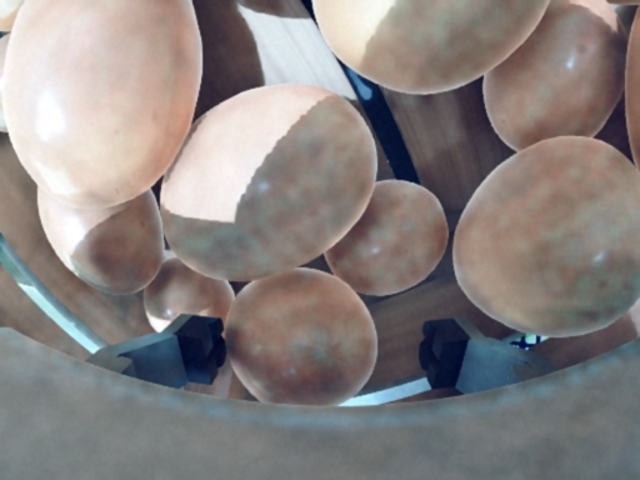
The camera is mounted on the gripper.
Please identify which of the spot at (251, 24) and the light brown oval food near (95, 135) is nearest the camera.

That would be the light brown oval food near (95, 135).

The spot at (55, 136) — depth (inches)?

It's 1.3 in away.

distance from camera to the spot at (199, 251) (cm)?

Roughly 6.7 cm.

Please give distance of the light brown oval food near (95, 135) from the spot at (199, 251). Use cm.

3.9 cm or so.

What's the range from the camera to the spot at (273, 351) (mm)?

The camera is 66 mm from the spot at (273, 351).

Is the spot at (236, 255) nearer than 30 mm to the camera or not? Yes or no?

No.

